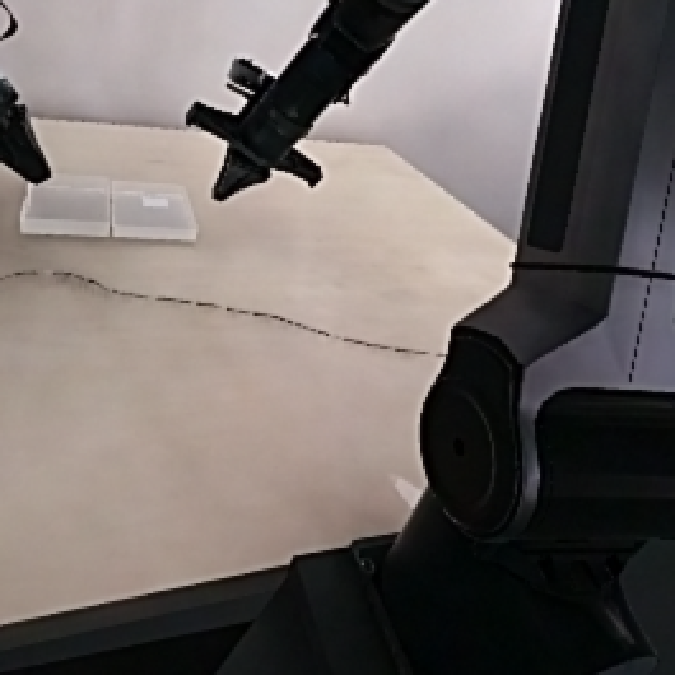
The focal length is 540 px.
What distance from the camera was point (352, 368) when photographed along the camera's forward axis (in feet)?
1.625

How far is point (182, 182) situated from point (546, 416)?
57.7cm

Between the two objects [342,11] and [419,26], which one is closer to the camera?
[342,11]

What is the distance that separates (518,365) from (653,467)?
0.206 ft

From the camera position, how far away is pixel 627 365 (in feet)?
0.737

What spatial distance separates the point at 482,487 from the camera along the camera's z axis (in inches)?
8.90

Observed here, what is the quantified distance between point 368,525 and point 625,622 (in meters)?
0.158

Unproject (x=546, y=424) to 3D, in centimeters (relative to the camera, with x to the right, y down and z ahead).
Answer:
(6.8, 2.4, 22.0)

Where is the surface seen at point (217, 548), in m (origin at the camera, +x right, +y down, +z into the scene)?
(-0.075, 0.113, 0.340)

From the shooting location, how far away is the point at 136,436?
1.217ft

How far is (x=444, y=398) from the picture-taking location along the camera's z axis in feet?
0.807

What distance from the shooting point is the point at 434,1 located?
85.1 cm

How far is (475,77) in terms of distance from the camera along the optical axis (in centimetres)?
99.3

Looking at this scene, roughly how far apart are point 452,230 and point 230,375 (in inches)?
17.99

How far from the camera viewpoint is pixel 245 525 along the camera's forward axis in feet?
1.168
